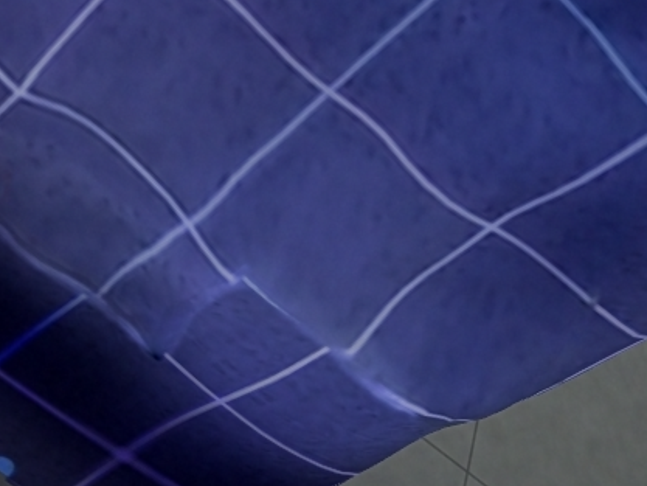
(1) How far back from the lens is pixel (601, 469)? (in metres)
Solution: About 2.34m.
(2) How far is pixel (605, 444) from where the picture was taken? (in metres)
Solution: About 2.38m.
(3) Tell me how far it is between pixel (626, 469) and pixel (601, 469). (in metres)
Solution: About 0.07m.
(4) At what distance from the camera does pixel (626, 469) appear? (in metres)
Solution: About 2.38m.
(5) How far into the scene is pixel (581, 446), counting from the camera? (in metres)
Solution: About 2.33m.
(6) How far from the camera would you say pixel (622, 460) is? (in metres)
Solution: About 2.39m.
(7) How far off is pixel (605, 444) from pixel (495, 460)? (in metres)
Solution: About 0.29m.
